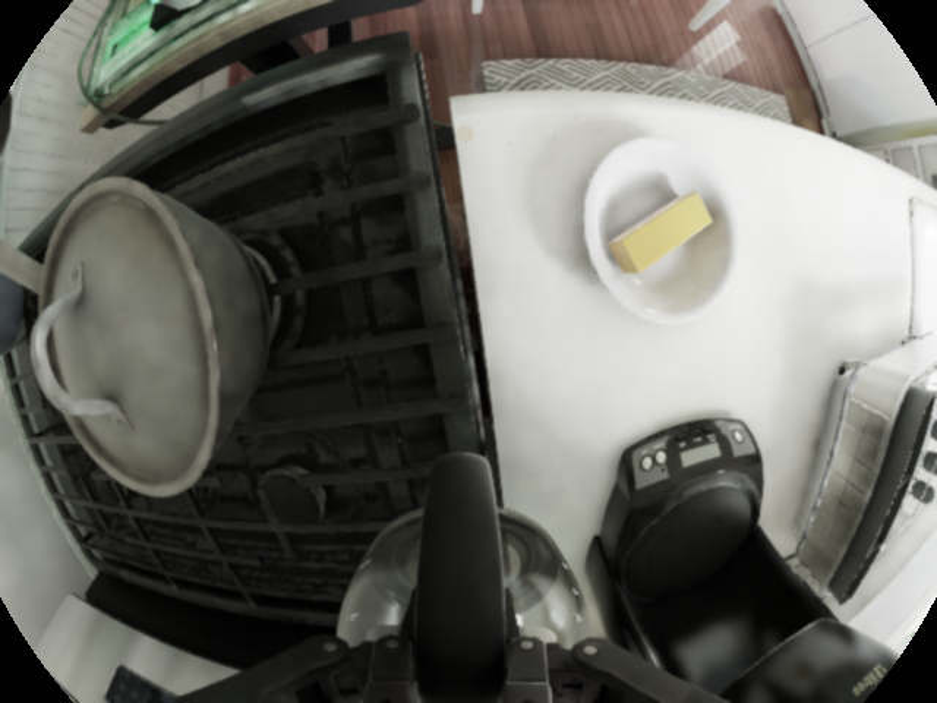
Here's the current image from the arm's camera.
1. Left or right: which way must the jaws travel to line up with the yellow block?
Right
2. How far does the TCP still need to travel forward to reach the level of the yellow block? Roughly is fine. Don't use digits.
Seven centimetres
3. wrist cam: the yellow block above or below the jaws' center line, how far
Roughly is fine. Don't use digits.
Up twenty-one centimetres
